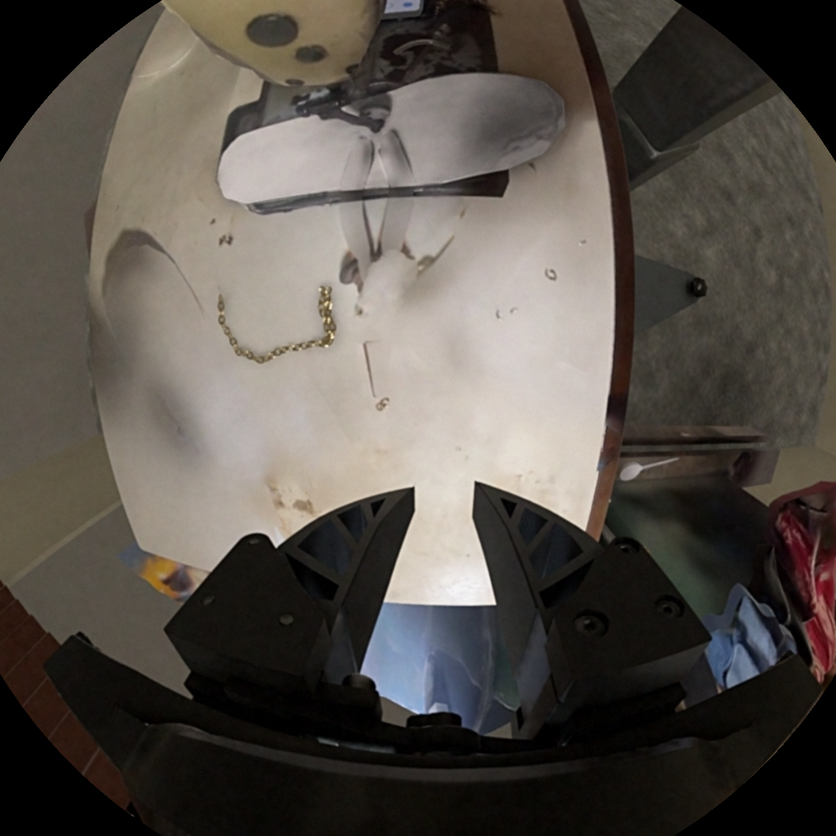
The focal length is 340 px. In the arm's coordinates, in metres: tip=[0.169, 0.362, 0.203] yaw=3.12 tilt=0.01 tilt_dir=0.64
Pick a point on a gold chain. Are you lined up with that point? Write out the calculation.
Gold chain: pixel (322, 294)
Where the gripper would land: (443, 420)
Offset right in the picture: about -0.077 m
Offset up in the picture: about 0.085 m
Picture right, in the arm's axes = (cos(yaw), sin(yaw)) = (cos(3.12), sin(3.12)) = (-1.000, 0.022)
Picture up, in the arm's axes = (-sin(yaw), cos(yaw)) = (-0.022, -1.000)
Move = offset right * picture right + offset up * picture up = -0.077 * (-1.000, 0.022) + 0.085 * (-0.022, -1.000) = (0.075, -0.087) m
New position = tip + move = (0.169, 0.362) + (0.075, -0.087) = (0.244, 0.275) m
Length of the move = sqrt(0.075^2 + (-0.087)^2) = 0.115 m
Lined up (within 0.02 m)? 0.115 >= 0.02, so no
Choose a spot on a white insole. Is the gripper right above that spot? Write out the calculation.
White insole: pixel (482, 138)
Where the gripper would land: (443, 420)
Offset right in the picture: about 0.028 m
Offset up in the picture: about 0.194 m
Picture right, in the arm's axes = (cos(yaw), sin(yaw)) = (cos(3.12), sin(3.12)) = (-1.000, 0.022)
Picture up, in the arm's axes = (-sin(yaw), cos(yaw)) = (-0.022, -1.000)
Move = offset right * picture right + offset up * picture up = 0.028 * (-1.000, 0.022) + 0.194 * (-0.022, -1.000) = (-0.032, -0.193) m
New position = tip + move = (0.169, 0.362) + (-0.032, -0.193) = (0.137, 0.169) m
Length of the move = sqrt((-0.032)^2 + (-0.193)^2) = 0.196 m
Lined up (within 0.02 m)? 0.196 >= 0.02, so no
